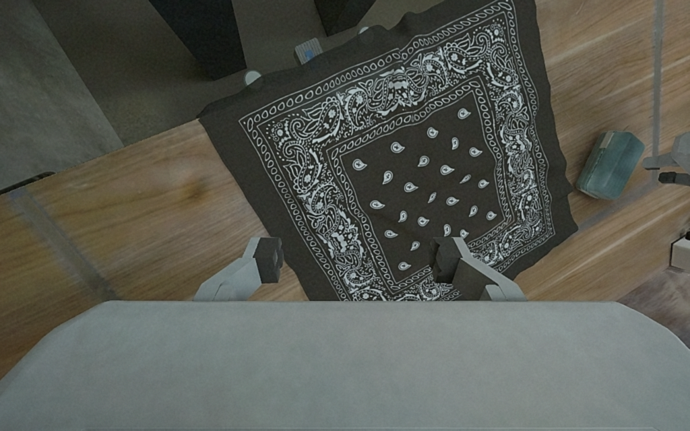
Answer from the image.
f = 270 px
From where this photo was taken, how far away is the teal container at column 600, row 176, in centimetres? 51.4 cm
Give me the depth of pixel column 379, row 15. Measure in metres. 1.189 m
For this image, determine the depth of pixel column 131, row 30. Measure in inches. 38.4 in
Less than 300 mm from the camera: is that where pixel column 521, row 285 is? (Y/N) N
